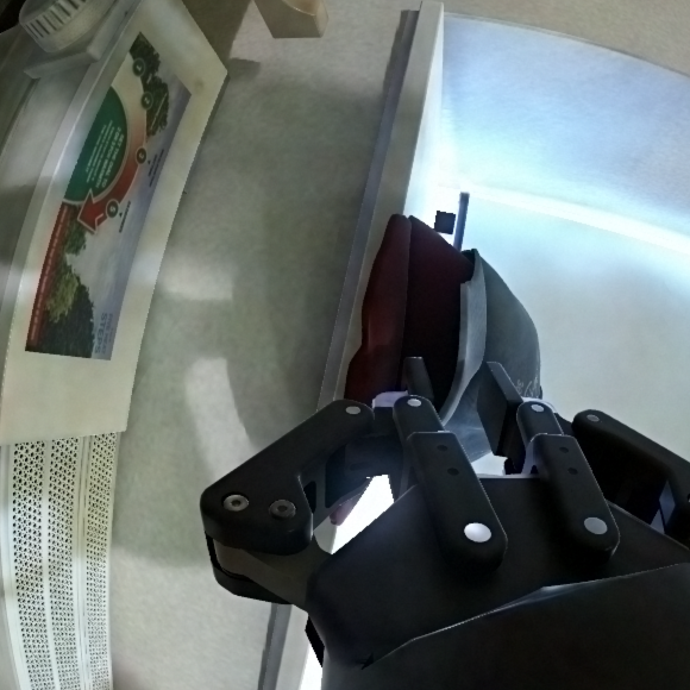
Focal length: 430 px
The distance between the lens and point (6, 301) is 178 millimeters.
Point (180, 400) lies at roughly 293 millimeters from the camera.
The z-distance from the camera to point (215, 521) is 77 millimeters.
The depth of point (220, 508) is 79 millimeters.
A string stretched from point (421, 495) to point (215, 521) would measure 43 millimeters.
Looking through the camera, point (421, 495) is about 89 millimeters away.
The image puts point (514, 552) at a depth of 71 millimeters.
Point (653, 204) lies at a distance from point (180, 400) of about 625 millimeters.
